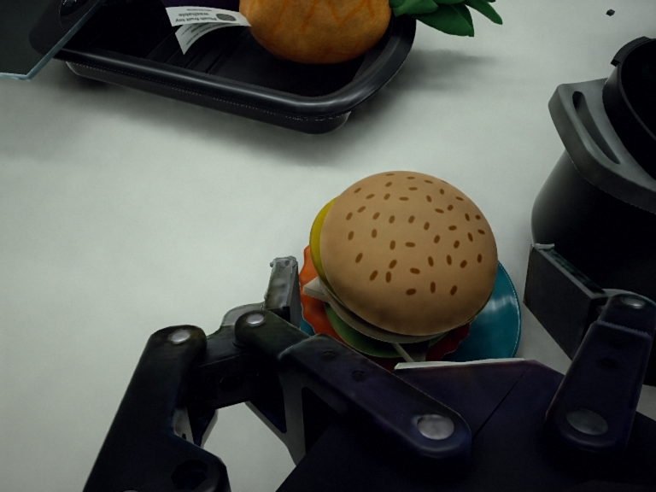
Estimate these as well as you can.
### Please determine how far apart the spot at pixel <230, 34> and the spot at pixel <303, 7> are.
[A] 10.4 cm
[B] 18.0 cm
[C] 31.0 cm
[D] 6.1 cm
[A]

### What is the distance between the camera and the spot at pixel <343, 69>?
[A] 20.0 cm
[B] 30.6 cm
[C] 13.0 cm
[B]

### The spot at pixel <65, 168> vs the spot at pixel <467, 419>: is the first one farther from the camera?
[A] No
[B] Yes
[B]

### Quick one: depth of the spot at pixel <222, 274>?
[A] 22.3 cm
[B] 35.4 cm
[C] 56.1 cm
[A]

### What's the camera depth reading for the spot at pixel <303, 7>?
[A] 25.1 cm
[B] 12.8 cm
[A]

